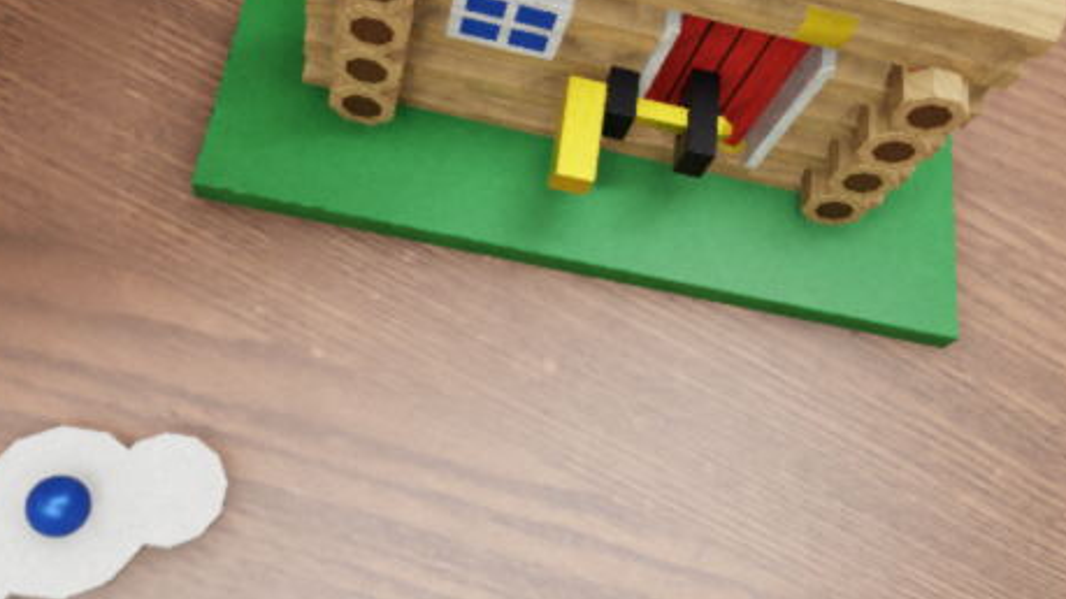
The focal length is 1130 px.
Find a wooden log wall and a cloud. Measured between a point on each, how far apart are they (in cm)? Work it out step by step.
Wooden log wall: at (844, 1), depth ~ 29.2 cm
Cloud: at (170, 507), depth ~ 30.1 cm
Offset across the image ~ 22.2 cm
Depth offset = 30.1 - 29.2 = 0.9 cm
Straight-line distance = sqrt(offset across the image**2 + depth offset**2) = sqrt(22.2**2 + 0.9**2) = 22.2 cm
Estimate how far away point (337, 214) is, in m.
0.34
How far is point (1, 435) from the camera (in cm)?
30.5
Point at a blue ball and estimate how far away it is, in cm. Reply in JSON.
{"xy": [59, 495], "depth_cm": 28.4}
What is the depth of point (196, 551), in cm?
30.5
